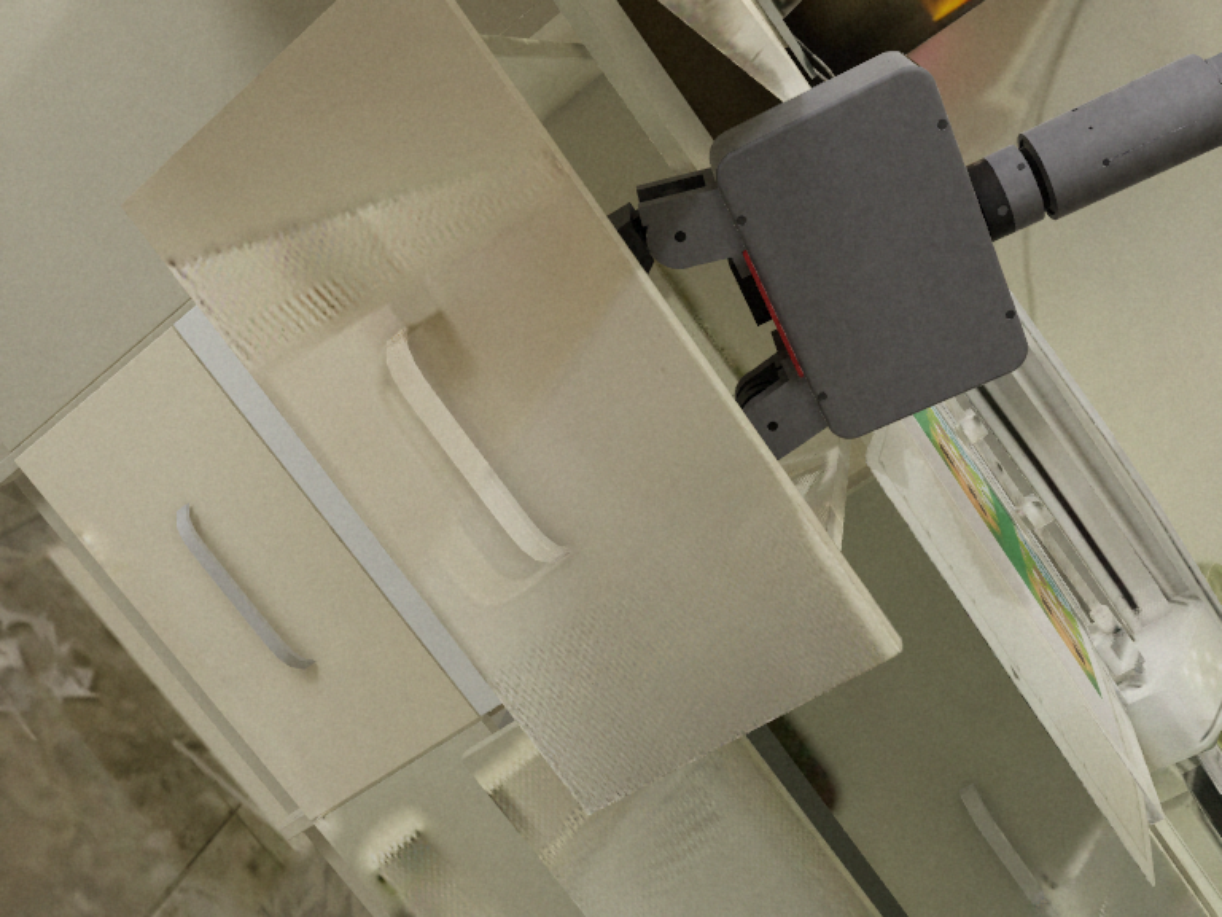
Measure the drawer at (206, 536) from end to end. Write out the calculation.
Actual size ≈ 41.6 cm
Endpoints: (93, 393), (391, 770)
Size in pixels = √((391 − 93)² + (770 − 393)²) = 481 px
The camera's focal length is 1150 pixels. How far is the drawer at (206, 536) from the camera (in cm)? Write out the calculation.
Distance = focal length × actual size / size in pixels = 1150 × 41.6 / 481 = 99.5 cm
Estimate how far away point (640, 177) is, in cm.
95.8
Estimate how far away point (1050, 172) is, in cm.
56.7
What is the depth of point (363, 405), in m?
0.603
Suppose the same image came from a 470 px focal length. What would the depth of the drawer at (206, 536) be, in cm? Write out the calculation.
Distance = focal length × actual size / size in pixels = 470 × 41.6 / 481 = 40.6 cm
